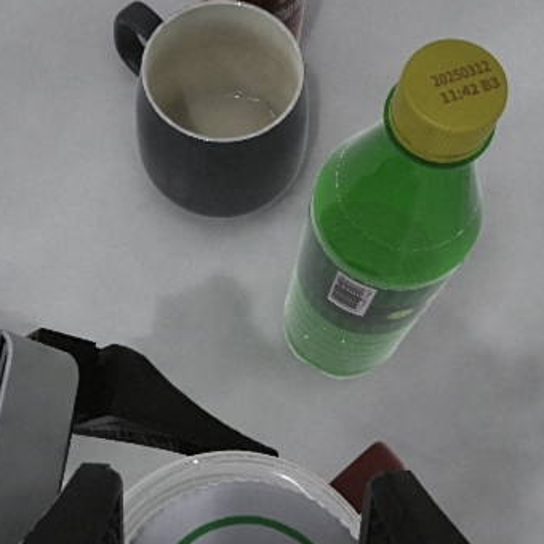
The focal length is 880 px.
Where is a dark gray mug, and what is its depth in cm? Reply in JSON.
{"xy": [213, 52], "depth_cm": 47.9}
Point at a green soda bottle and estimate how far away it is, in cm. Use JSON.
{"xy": [364, 258], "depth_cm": 30.3}
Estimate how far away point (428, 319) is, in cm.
47.8
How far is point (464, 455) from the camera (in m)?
0.46
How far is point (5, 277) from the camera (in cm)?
48.0
